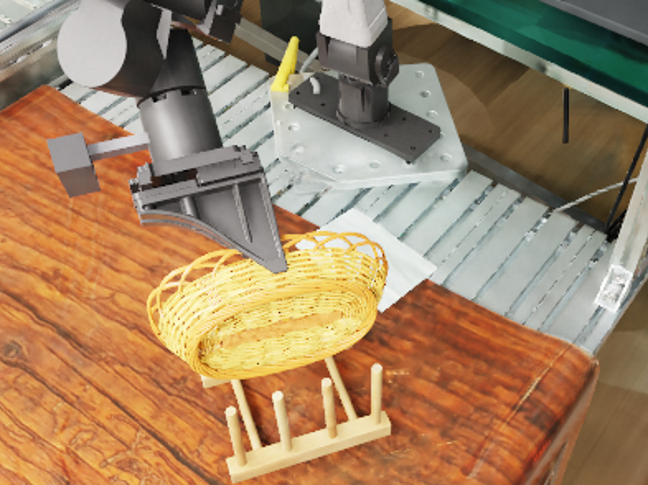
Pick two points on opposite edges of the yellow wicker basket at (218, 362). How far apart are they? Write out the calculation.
Physical size ~ 20.0 cm
Opposite edges: (155, 333), (385, 278)
Apparent size = sqrt((385 - 155)**2 + (333 - 278)**2) = 236 px
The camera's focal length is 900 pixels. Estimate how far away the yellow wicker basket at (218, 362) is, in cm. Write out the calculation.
Depth = focal length * physical size / apparent size = 900 * 20.0 / 236 = 76.3 cm
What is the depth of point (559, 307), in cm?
100.9
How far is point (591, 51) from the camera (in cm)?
133.1
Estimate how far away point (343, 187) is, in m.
1.086
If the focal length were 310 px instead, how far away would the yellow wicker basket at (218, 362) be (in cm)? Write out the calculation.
Depth = focal length * physical size / apparent size = 310 * 20.0 / 236 = 26.3 cm
